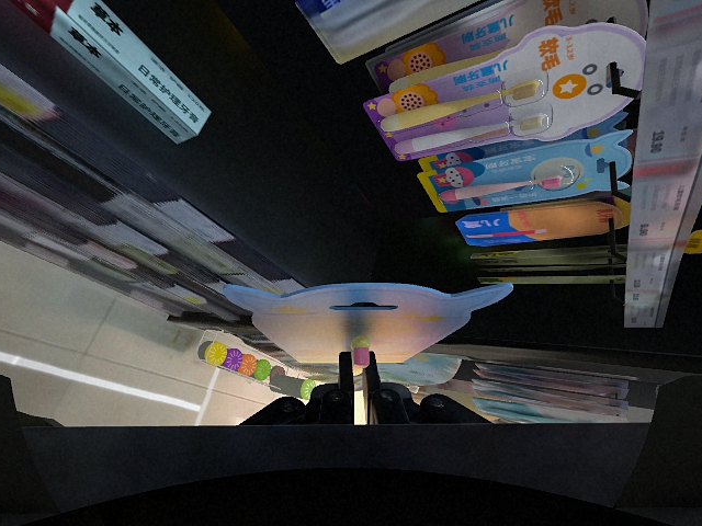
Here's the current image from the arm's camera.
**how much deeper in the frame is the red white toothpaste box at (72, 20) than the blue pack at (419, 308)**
Roughly 194 millimetres.

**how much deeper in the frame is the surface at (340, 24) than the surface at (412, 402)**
Roughly 153 millimetres.

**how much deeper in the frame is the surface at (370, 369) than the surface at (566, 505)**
Roughly 141 millimetres.

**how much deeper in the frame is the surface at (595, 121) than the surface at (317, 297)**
Roughly 195 millimetres.

